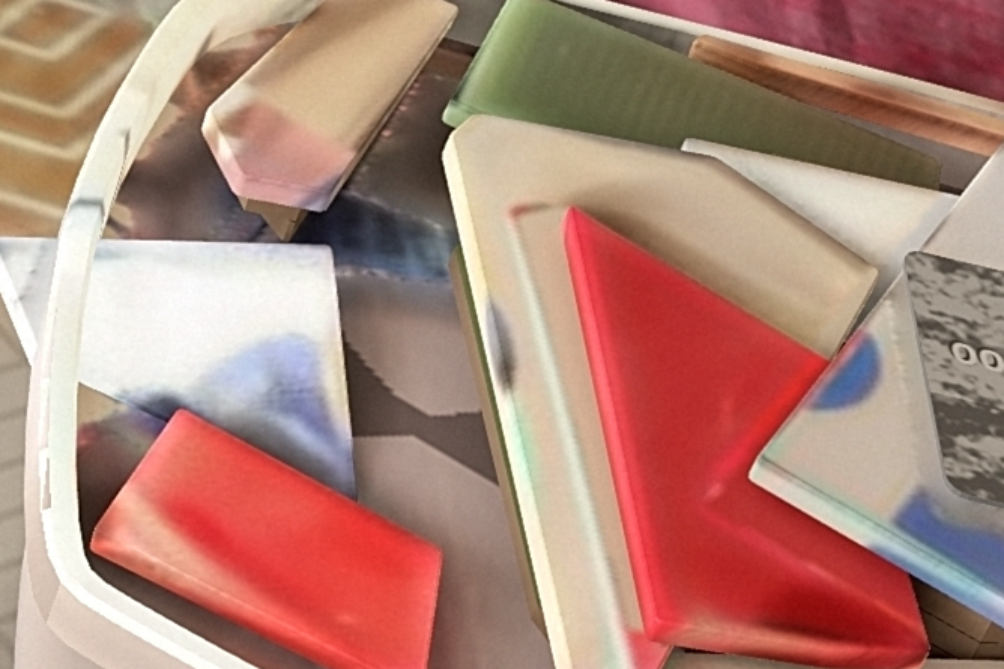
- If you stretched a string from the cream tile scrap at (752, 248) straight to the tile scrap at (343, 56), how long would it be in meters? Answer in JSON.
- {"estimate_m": 0.067}
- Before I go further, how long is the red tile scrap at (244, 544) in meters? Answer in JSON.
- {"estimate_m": 0.043}
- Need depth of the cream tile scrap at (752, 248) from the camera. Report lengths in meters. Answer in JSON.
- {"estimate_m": 0.624}
